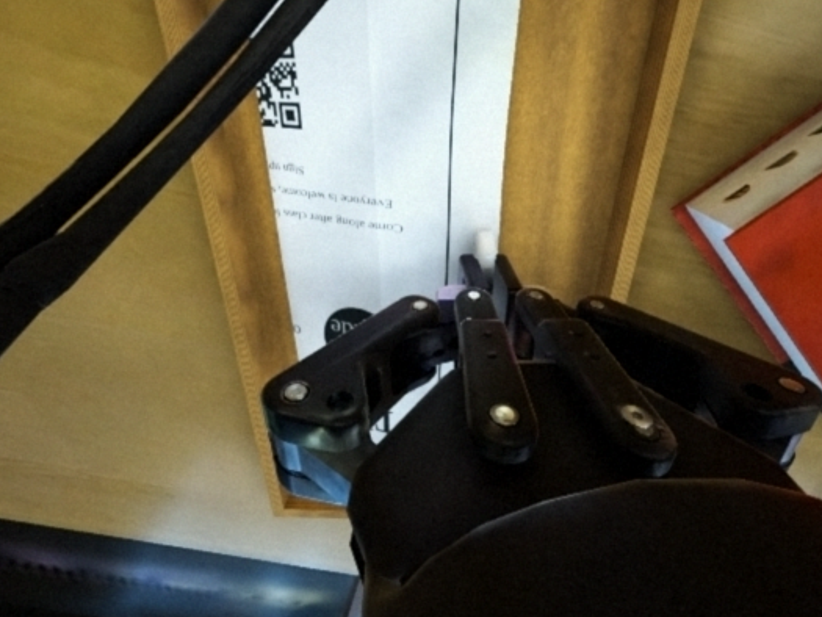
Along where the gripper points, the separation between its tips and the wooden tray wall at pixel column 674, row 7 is 1 cm.
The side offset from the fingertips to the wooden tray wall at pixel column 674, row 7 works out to 7 cm to the right.
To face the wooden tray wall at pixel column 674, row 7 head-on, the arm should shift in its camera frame up.
